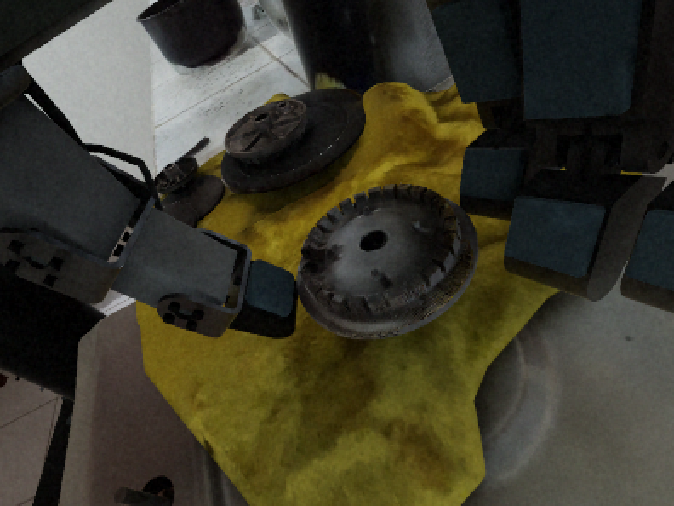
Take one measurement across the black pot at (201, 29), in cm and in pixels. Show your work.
Real size ≈ 14.8 cm
Edge pixels: (160, 49), (237, 0)
Apparent size = √((237 − 160)² + (49 − 0)²) = 91 px
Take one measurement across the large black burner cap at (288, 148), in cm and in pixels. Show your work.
Real size ≈ 12.6 cm
Edge pixels: (239, 190), (358, 92)
Apparent size = √((358 − 239)² + (190 − 92)²) = 154 px
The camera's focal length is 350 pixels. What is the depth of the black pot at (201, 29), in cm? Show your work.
Depth = focal length × real size / apparent size = 350 × 14.8 / 91 = 56.9 cm
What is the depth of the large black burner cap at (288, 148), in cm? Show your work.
Depth = focal length × real size / apparent size = 350 × 12.6 / 154 = 28.6 cm
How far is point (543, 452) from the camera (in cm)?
12.6
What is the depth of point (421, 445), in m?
0.125
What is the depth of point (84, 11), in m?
0.074
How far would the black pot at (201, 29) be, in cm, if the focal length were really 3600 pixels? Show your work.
Depth = focal length × real size / apparent size = 3600 × 14.8 / 91 = 585.5 cm
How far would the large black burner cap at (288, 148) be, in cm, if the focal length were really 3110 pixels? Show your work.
Depth = focal length × real size / apparent size = 3110 × 12.6 / 154 = 254.5 cm
